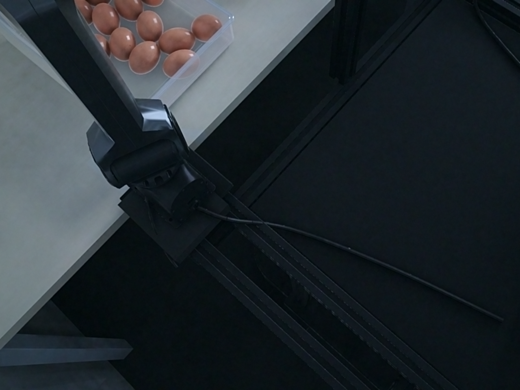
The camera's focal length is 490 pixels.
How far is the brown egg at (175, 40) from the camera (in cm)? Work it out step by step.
Real size ~ 5.8 cm
Endpoints: (158, 44), (194, 36)
Size in pixels = sqrt((194 - 158)**2 + (44 - 36)**2) = 37 px
Depth = focal length * real size / size in pixels = 490 * 5.8 / 37 = 76.8 cm
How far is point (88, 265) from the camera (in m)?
1.484
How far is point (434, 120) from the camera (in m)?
0.730
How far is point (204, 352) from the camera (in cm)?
137.7
